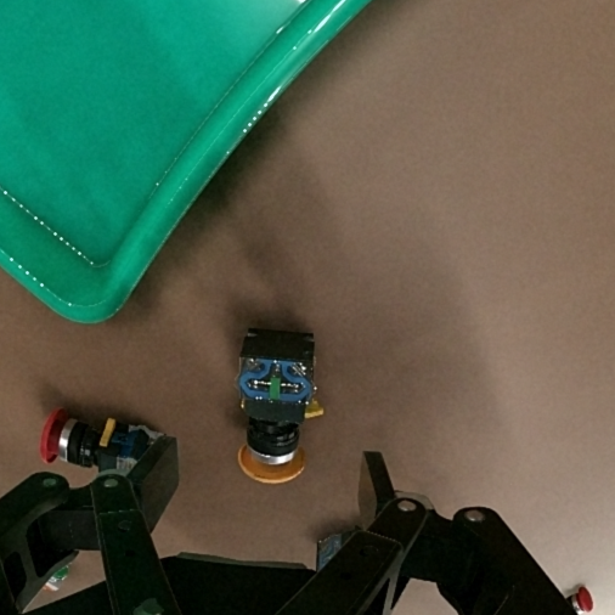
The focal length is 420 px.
<question>Does pixel x=10, y=560 lie farther from the camera than pixel x=336, y=519? (yes/no)</question>
<answer>No</answer>
<question>Can you see whether pixel x=147, y=581 or pixel x=364, y=215 is farther from the camera?</question>
<answer>Pixel x=364, y=215</answer>
<question>I need to know: is pixel x=473, y=308 over 50 centimetres from the camera? (yes/no)</question>
<answer>No</answer>
<question>depth from camera for pixel x=580, y=124
Round it. Don't use digits.</question>
<answer>Sixteen centimetres</answer>
<question>i need the depth for pixel x=67, y=292
Round it. Don't use digits.</question>
<answer>Eighteen centimetres</answer>
